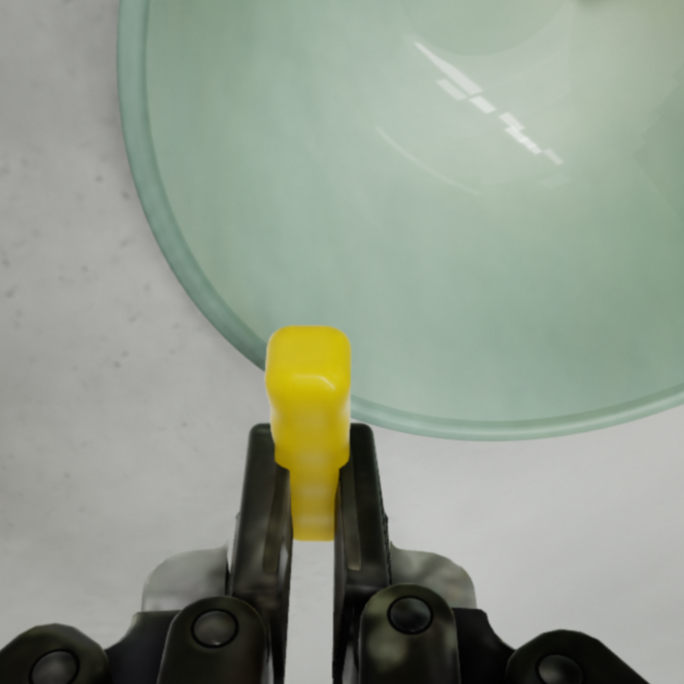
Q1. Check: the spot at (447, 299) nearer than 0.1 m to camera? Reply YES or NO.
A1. NO

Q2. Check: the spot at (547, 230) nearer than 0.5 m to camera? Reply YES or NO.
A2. YES

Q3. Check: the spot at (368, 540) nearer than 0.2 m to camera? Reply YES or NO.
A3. YES

